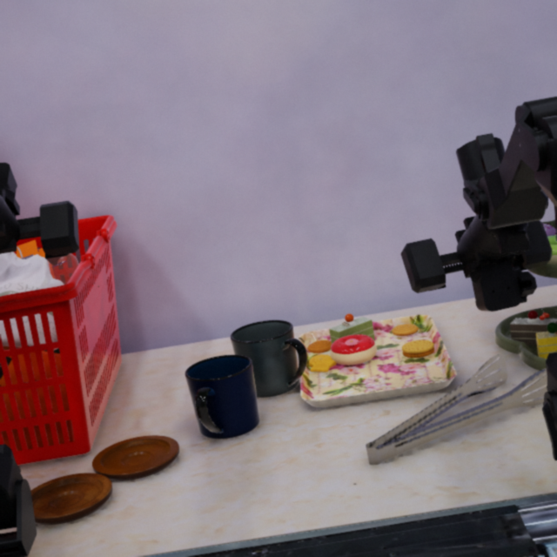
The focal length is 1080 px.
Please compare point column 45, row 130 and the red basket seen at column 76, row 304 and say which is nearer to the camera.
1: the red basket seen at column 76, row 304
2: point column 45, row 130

1

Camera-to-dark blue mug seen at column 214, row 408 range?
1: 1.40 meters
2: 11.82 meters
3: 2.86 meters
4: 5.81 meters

1

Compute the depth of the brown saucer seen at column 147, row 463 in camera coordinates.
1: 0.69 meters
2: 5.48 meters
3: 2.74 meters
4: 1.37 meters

4

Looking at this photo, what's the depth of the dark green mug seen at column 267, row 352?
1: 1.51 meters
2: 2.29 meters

1

